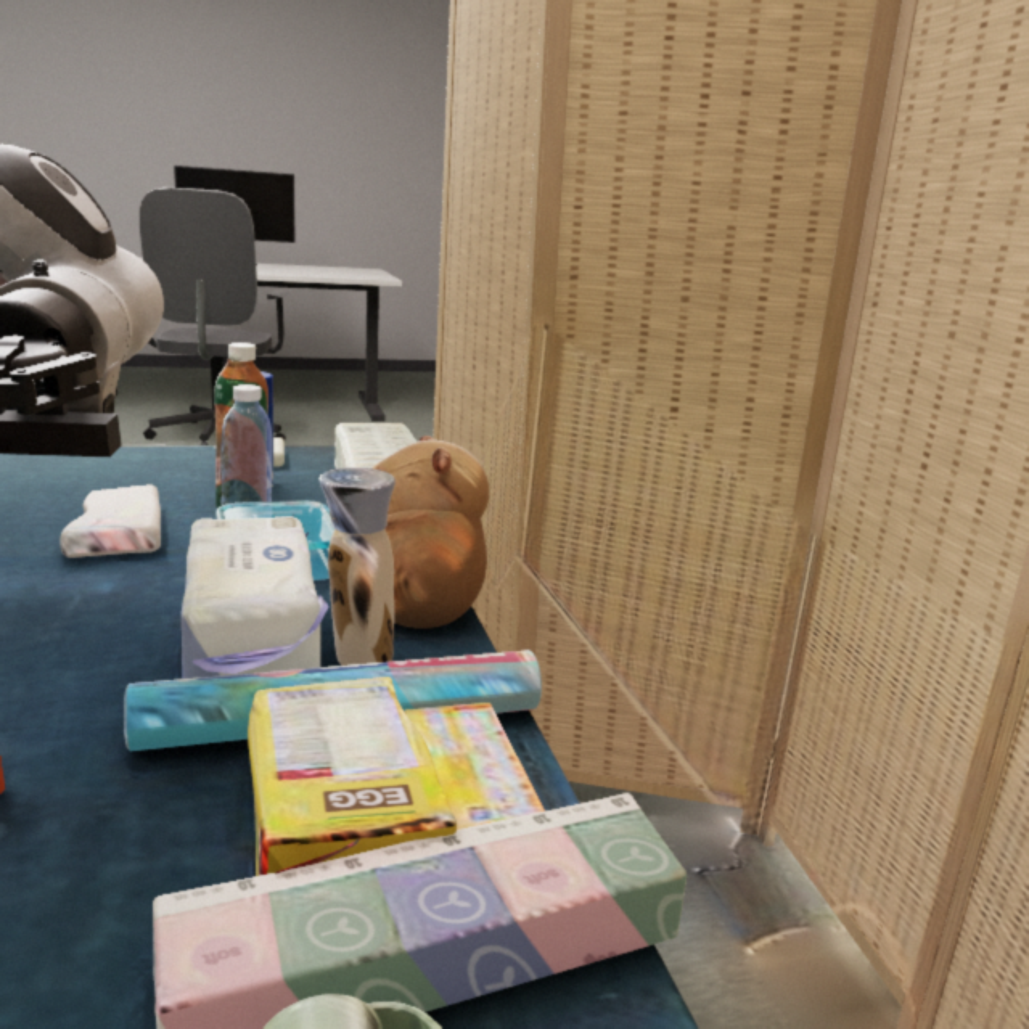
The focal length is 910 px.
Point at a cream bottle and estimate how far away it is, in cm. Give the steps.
Pixel: (362, 631)
Opposite edges: (331, 597), (393, 597)
Span in the image = 393 - 331 = 62 px
True span: about 5.0 cm
Distance from the camera = focal length * true span / span in the image = 910 * 5.0 / 62 = 73.4 cm
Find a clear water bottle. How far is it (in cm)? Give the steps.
Pixel: (241, 447)
Opposite edges: (221, 452), (271, 452)
Span in the image = 271 - 221 = 50 px
True span: about 5.5 cm
Distance from the camera = focal length * true span / span in the image = 910 * 5.5 / 50 = 100.1 cm
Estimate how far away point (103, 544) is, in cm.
95.0
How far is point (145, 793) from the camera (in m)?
0.591
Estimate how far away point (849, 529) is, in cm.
146.2
